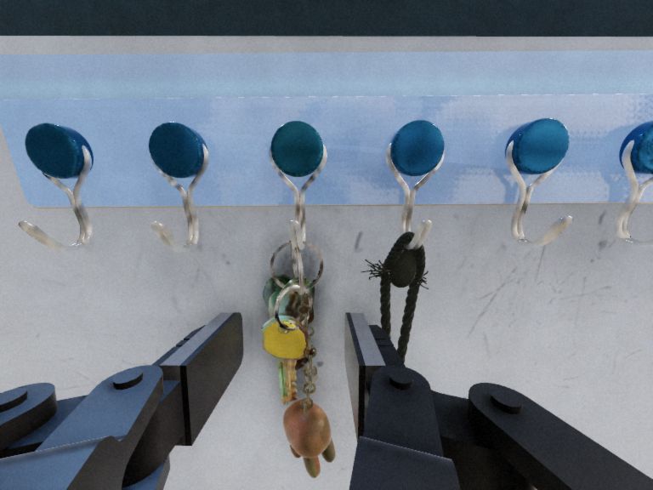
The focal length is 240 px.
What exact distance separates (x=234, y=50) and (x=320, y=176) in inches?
2.07

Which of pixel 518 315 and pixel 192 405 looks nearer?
pixel 192 405

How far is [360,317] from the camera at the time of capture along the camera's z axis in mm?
88

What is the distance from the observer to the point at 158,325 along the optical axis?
0.115m

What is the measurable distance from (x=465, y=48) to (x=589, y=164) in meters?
0.067

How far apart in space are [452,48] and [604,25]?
52mm

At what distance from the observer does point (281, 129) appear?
0.084 meters

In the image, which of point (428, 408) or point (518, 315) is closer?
point (428, 408)

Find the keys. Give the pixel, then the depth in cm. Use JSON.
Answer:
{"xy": [292, 308], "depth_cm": 10.0}

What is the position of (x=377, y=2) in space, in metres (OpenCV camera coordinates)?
(0.017, -0.082, 0.082)

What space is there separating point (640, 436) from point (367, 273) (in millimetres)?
183

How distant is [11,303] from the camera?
0.112 meters

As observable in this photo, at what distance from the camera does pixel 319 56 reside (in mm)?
86

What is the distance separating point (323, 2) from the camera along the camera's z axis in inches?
3.22

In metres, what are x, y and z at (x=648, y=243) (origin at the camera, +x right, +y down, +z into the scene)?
(0.118, 0.000, 0.088)

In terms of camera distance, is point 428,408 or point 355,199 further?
point 355,199

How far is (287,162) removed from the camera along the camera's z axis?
8.7 centimetres

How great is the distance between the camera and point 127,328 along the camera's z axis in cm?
11.5
